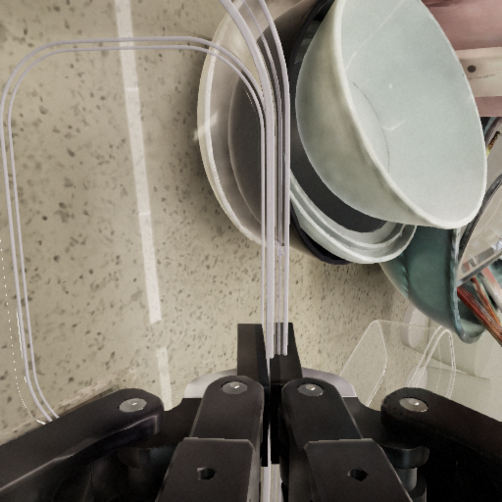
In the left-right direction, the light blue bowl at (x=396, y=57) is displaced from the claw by 4 inches to the right.
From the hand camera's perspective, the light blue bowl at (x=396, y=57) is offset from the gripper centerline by 5 inches up.
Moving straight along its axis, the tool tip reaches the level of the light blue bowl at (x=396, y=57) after 8 inches.
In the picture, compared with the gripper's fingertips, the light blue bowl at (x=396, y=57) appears higher.
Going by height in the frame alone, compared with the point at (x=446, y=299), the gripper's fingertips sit lower.
